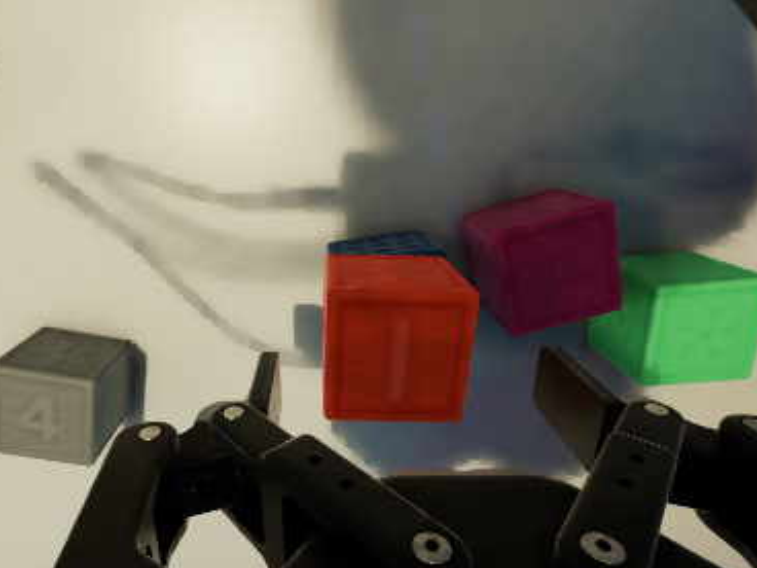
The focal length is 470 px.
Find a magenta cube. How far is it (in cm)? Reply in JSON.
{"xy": [556, 270], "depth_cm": 21.8}
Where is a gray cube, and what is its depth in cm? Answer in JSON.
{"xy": [58, 400], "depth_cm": 24.2}
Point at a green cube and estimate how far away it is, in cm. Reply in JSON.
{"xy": [710, 330], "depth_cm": 22.8}
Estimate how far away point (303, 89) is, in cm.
24.1
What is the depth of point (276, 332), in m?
0.288
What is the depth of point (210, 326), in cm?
28.6
